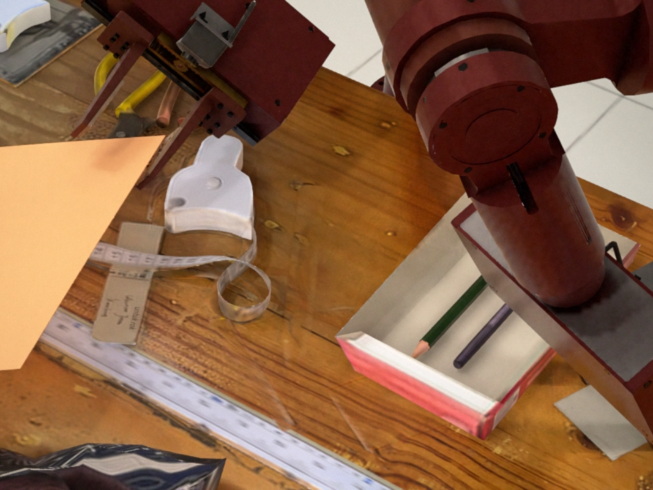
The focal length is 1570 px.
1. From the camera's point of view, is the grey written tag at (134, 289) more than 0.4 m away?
Yes.
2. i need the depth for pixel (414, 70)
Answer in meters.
0.657 m.
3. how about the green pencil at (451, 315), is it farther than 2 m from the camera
No.
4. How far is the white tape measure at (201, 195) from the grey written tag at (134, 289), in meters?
0.082 m.
